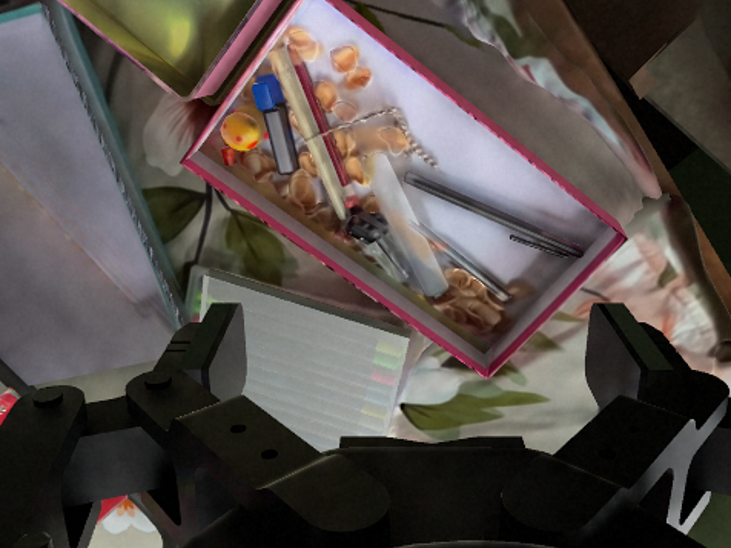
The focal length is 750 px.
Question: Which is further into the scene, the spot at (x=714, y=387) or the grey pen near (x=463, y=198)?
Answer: The grey pen near (x=463, y=198)

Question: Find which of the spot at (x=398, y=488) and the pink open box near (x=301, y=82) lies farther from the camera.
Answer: The pink open box near (x=301, y=82)

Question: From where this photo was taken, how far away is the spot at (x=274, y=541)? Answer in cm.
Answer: Approx. 10.2 cm

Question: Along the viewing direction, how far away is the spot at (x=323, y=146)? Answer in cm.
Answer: Approx. 55.0 cm

